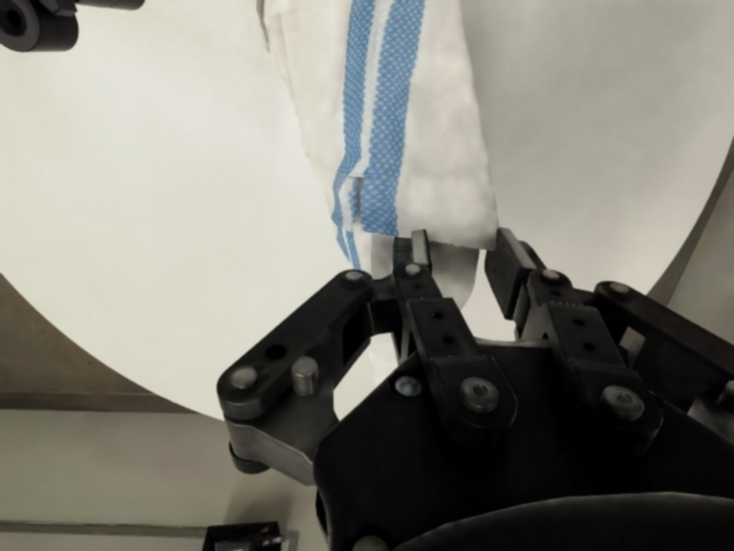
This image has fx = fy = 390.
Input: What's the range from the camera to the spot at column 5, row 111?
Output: The z-distance from the camera to the spot at column 5, row 111 is 415 millimetres.
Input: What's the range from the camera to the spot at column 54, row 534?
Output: The z-distance from the camera to the spot at column 54, row 534 is 1199 millimetres.
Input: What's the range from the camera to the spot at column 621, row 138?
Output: The z-distance from the camera to the spot at column 621, row 138 is 408 millimetres.
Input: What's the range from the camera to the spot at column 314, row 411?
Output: The z-distance from the camera to the spot at column 314, row 411 is 83 millimetres.
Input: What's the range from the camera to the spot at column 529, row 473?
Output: The z-distance from the camera to the spot at column 529, row 473 is 67 millimetres.
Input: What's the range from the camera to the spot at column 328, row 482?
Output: The z-distance from the camera to the spot at column 328, row 482 is 66 millimetres.
